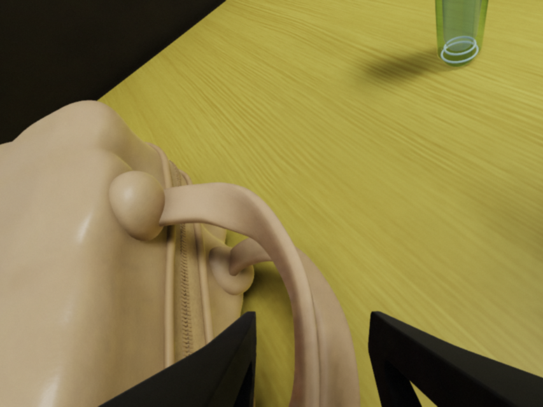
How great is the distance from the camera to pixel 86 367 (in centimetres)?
9.4

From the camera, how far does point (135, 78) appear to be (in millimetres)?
538

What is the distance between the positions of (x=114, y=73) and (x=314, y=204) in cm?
47.3

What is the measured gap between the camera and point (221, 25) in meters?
0.512

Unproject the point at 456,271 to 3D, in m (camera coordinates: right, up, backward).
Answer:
(0.110, -0.041, -0.182)

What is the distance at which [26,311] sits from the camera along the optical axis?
0.100 meters

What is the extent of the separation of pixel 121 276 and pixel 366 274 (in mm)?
146

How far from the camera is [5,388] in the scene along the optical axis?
8.6 centimetres

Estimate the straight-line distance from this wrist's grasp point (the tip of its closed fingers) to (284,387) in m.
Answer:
0.116

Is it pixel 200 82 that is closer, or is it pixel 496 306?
pixel 496 306

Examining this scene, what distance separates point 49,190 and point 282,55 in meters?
0.330

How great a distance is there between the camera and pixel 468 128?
9.00 inches

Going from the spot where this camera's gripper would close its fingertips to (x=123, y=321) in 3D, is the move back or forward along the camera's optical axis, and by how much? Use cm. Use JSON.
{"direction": "forward", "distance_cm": 1.7}

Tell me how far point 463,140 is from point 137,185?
8.72 inches

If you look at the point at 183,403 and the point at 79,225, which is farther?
the point at 79,225

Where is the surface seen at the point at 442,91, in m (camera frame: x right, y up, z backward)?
(0.144, 0.094, -0.257)

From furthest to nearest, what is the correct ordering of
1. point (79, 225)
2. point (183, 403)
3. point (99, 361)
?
point (79, 225) → point (99, 361) → point (183, 403)

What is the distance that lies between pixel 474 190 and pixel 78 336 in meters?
0.227

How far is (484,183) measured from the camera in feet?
0.664

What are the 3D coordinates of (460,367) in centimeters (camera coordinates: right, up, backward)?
(3.2, -2.8, -5.2)

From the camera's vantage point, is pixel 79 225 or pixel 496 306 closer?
pixel 79 225

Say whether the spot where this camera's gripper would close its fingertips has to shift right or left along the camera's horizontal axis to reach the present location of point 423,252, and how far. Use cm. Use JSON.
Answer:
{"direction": "right", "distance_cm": 8.4}

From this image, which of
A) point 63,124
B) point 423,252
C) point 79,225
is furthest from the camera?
point 423,252

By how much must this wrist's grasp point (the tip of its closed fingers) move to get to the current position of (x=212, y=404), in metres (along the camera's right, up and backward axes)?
(-0.021, 0.012, 0.054)

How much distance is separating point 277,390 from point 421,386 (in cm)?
14.9

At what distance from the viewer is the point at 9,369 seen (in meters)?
0.089

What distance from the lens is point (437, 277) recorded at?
0.607 ft
